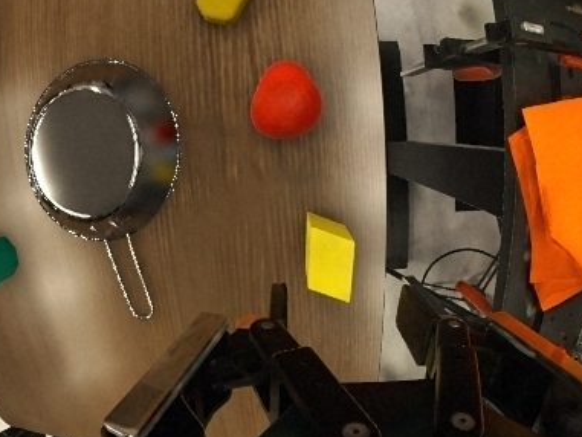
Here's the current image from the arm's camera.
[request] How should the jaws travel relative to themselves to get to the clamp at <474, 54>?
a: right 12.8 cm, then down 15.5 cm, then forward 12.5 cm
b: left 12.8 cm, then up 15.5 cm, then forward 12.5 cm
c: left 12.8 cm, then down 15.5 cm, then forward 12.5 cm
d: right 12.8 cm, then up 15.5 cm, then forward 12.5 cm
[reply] d
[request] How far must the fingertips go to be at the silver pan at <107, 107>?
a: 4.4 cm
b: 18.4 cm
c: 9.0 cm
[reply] b
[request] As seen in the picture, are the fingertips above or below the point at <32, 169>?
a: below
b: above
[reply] a
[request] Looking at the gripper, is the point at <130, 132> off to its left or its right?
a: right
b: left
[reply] b
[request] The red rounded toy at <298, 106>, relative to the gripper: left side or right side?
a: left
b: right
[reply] a
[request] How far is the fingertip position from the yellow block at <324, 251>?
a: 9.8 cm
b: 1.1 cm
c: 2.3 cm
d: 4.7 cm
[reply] d
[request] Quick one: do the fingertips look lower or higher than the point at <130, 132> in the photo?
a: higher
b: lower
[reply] b
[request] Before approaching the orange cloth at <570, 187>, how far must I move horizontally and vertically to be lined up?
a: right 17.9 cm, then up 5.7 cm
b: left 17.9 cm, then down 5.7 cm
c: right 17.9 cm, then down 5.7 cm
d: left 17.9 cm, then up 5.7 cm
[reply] a
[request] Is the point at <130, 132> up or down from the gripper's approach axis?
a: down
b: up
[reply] b
